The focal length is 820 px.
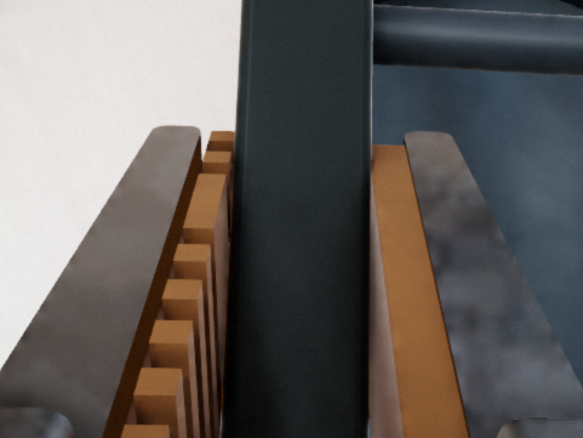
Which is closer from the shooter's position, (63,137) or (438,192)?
(438,192)

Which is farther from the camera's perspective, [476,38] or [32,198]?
[32,198]

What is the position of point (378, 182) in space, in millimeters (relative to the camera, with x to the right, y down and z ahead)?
(7, -3, 61)

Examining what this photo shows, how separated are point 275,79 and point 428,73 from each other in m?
0.218

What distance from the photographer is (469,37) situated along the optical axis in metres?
0.069

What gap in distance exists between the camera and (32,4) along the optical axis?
29.0cm

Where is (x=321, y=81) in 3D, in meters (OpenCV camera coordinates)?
(0.002, -0.011, 0.065)

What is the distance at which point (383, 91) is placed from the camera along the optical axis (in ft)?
0.894

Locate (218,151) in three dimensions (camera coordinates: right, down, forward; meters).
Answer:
(-0.006, -0.005, 0.066)

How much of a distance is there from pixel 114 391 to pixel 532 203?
0.238m

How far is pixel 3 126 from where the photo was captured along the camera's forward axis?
278mm

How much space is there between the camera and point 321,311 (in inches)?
2.38

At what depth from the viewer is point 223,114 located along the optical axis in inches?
10.96

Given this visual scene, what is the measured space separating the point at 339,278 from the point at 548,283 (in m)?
0.208

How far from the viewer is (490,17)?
6.9 cm

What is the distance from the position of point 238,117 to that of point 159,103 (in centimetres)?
22.1

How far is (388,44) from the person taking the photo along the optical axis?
0.070 metres

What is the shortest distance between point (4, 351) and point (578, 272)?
18.1cm

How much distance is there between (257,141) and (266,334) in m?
0.015

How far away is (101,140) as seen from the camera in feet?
0.907

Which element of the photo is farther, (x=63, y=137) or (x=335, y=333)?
(x=63, y=137)
